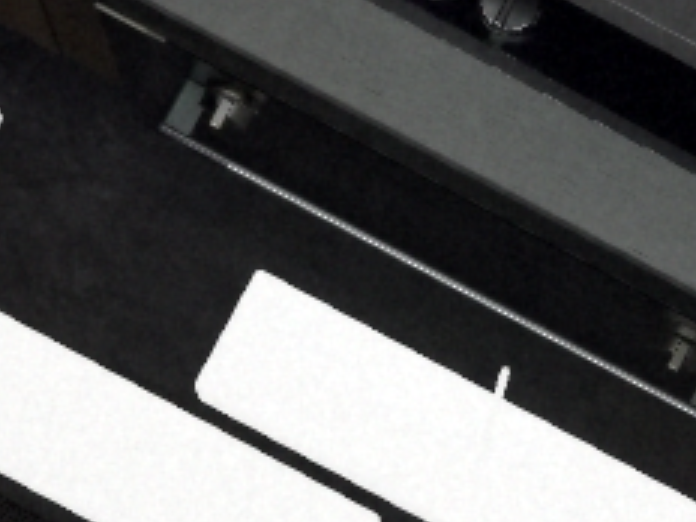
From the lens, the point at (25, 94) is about 445 centimetres away.
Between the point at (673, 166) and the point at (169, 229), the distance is 95 centimetres.
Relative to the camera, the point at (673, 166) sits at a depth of 357 centimetres.
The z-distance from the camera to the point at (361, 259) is 443 centimetres.
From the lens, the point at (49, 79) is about 445 centimetres away.
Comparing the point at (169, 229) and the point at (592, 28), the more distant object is the point at (169, 229).
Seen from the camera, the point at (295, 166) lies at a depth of 404 centimetres.
